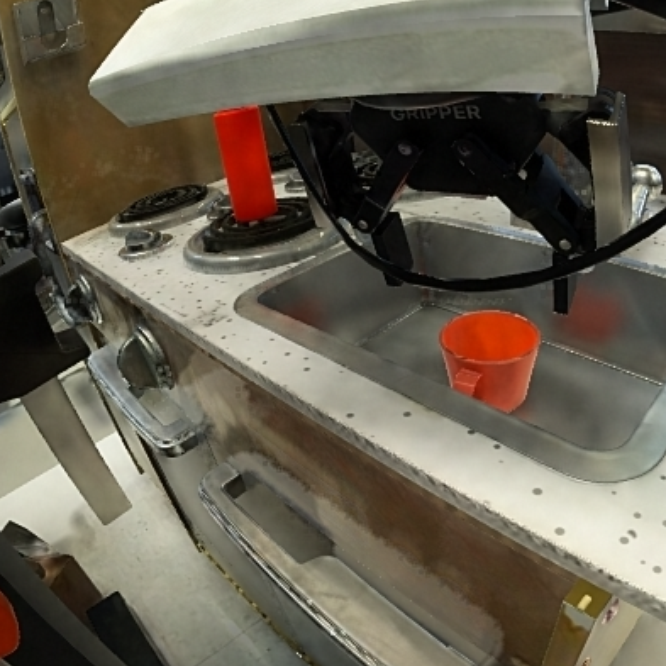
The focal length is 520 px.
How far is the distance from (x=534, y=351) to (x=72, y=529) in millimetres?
975

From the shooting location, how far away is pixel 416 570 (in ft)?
0.684

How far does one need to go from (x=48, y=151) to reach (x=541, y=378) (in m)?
0.548

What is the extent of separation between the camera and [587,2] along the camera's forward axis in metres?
0.063

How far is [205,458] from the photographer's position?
43.8 cm

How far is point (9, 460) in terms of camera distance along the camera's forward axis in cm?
113.0

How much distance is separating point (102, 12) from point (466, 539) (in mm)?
633

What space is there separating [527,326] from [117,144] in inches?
20.05

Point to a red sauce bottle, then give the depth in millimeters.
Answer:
(244, 177), 375 millimeters

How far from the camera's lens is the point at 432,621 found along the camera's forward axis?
23.0 centimetres

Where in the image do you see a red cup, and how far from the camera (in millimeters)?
(480, 371), 268 millimeters

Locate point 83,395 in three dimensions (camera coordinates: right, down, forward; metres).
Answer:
(-0.694, 0.167, 1.338)

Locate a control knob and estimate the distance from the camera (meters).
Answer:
[143,358], 0.376 meters

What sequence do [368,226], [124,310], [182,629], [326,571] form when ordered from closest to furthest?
1. [368,226]
2. [326,571]
3. [124,310]
4. [182,629]

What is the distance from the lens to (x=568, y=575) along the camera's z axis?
13.4 cm

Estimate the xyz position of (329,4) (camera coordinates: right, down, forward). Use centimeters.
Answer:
(-0.2, -6.1, 8.4)

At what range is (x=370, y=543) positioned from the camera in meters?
0.232

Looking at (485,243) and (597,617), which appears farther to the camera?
(485,243)

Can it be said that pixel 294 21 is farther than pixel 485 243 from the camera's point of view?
No

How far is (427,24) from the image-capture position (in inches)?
2.95
